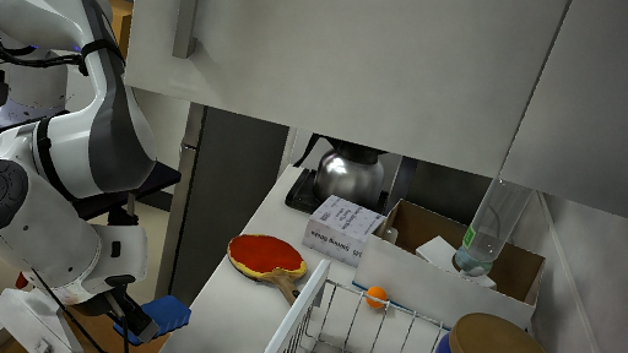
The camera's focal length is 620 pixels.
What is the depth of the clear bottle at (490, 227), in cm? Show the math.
True size ≈ 6.6 cm
Opposite edges: (473, 219), (507, 236)
Size in the image = √((507 − 473)² + (236 − 219)²) = 38 px
Distance from the camera = focal length × true size ÷ size in the image = 620 × 6.6 ÷ 38 = 107.7 cm
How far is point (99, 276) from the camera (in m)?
0.686
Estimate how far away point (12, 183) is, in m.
0.591
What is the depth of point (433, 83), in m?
0.529
